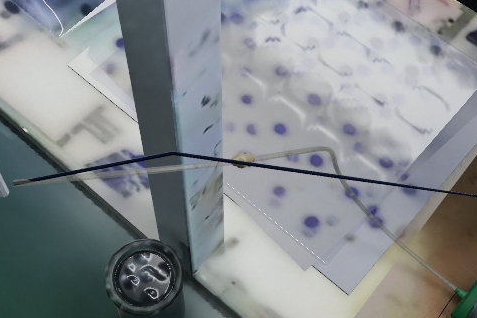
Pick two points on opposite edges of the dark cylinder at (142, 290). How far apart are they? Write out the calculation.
True span ≈ 6.3 cm
Endpoints: (106, 290), (183, 290)
Span in the image = 183 − 106 = 77 px
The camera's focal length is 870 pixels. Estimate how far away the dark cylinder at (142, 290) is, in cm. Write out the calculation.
Distance = focal length × true span ÷ span in the image = 870 × 6.3 ÷ 77 = 71.2 cm
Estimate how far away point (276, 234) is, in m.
0.817
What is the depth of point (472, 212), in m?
0.835
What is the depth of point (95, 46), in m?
0.933
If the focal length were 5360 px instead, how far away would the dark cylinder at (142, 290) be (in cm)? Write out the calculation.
Distance = focal length × true span ÷ span in the image = 5360 × 6.3 ÷ 77 = 438.5 cm
